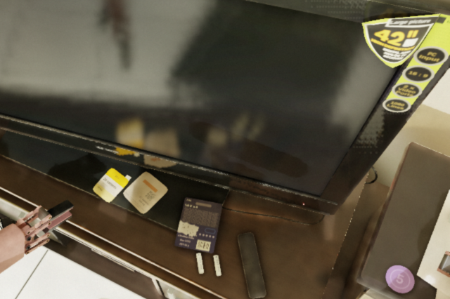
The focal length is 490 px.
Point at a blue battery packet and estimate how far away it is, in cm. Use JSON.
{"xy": [204, 225], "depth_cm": 106.6}
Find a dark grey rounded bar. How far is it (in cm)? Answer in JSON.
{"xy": [249, 248], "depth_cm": 104.4}
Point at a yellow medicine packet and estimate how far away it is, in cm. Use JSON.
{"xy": [111, 187], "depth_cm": 112.4}
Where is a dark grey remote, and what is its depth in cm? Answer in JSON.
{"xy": [249, 269], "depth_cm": 102.5}
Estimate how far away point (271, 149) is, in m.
0.868
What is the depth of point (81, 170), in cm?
115.3
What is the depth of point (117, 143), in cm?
105.8
